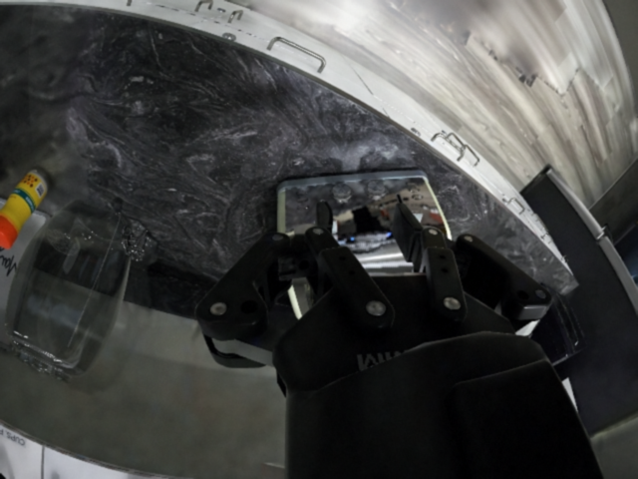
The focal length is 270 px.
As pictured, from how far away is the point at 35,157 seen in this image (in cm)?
33.4

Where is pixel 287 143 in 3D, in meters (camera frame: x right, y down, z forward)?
(-0.050, -0.153, 0.417)

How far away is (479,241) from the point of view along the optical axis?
12.1cm

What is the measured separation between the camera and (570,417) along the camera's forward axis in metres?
0.02

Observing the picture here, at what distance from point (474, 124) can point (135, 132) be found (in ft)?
4.95

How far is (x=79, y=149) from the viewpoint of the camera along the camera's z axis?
35.5 centimetres

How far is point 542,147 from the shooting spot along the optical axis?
52.08 inches

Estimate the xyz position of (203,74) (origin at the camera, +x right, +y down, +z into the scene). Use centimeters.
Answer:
(-16.1, -23.1, 31.4)

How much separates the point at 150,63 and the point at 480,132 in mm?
1553

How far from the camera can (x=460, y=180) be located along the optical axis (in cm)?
49.3

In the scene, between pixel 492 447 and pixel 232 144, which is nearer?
pixel 492 447

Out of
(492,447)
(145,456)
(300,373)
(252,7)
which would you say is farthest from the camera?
(252,7)

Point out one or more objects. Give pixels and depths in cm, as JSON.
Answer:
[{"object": "yellow bottle", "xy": [16, 212], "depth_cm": 30.0}, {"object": "clear container", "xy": [62, 257], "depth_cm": 32.8}]

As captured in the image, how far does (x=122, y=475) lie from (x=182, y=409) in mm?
353

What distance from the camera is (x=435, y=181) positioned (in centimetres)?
49.3

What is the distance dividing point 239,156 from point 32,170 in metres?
0.51

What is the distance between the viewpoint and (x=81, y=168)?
38.5 cm

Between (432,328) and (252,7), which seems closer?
(432,328)
